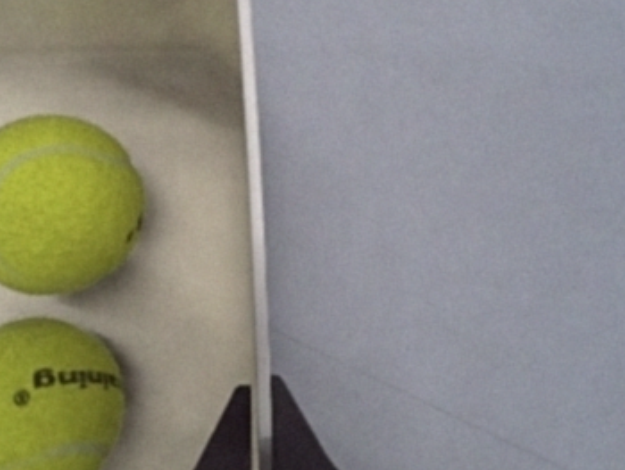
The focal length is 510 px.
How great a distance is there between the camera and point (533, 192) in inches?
9.34

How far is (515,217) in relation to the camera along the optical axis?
0.237 m

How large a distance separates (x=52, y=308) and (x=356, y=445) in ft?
0.476

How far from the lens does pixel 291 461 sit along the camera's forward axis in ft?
0.245

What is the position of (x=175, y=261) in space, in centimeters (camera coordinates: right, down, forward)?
(-6.0, 1.1, 21.9)

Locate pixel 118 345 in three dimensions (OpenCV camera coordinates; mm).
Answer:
(-84, 47, 219)

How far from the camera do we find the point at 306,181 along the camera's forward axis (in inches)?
9.09

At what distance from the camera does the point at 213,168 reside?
0.717ft

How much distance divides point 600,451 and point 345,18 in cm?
21.9

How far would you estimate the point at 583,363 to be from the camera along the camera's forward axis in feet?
0.794

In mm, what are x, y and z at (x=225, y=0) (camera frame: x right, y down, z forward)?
(-26, -70, 142)

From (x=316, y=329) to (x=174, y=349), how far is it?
2.48 inches

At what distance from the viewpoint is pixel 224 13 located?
15.4cm

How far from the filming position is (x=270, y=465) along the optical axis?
0.083 m

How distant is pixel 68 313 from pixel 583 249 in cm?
22.7

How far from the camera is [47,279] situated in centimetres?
16.4

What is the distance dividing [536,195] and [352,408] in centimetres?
12.4

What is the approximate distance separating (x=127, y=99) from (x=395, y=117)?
0.121m
